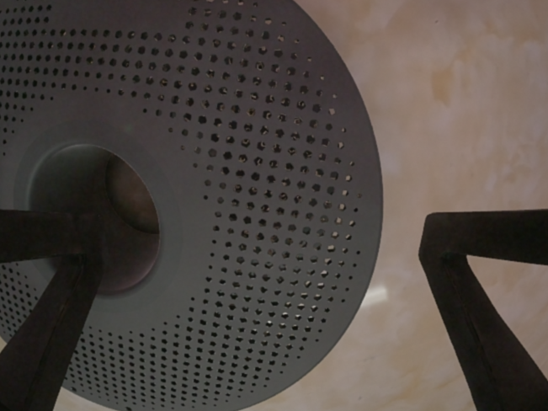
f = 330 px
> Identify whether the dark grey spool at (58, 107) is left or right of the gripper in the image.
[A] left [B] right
A
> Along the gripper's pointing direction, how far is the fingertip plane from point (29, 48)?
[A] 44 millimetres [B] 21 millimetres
B
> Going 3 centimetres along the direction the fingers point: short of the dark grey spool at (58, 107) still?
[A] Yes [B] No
B
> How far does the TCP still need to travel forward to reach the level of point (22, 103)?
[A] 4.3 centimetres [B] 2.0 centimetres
B
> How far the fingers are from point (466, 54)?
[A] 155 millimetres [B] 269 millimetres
A
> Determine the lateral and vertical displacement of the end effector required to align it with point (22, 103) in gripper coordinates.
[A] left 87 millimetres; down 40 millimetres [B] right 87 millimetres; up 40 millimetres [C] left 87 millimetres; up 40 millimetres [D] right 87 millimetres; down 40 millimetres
C
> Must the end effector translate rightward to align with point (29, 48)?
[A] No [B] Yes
A
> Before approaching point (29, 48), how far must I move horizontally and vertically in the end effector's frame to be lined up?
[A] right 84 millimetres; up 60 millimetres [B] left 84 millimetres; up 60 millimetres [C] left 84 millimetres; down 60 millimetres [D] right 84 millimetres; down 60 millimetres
B
